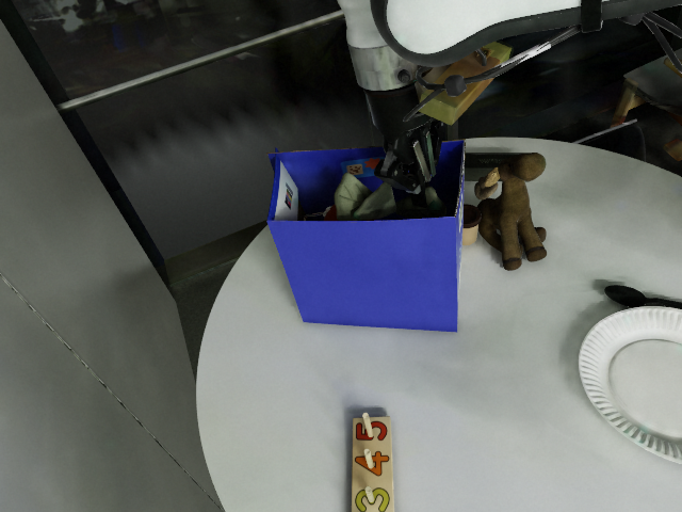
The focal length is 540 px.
1. Estimate how far from the lens the brown toy moose seen at (x=516, y=168) is.
It's 765 millimeters away.
2. Please report the distance between the lens and the wooden peg board seen at (x=376, y=478).
Close to 655 millimeters.
3. How far off is the black spoon seen at (x=619, y=292) from whoever took this picture?
About 792 millimeters from the camera.
4. How far from the camera would you say point (x=243, y=430) is?
About 741 millimeters from the camera.
5. How far is point (x=156, y=77) from point (x=214, y=508)?
My estimate is 1458 millimeters.
6. Give the depth of point (x=21, y=147) relative to the camera.
Its depth is about 1230 millimeters.
7. If I drew a straight line from the black spoon seen at (x=619, y=292) to point (x=370, y=459), how long would it be?
Looks like 445 millimeters.
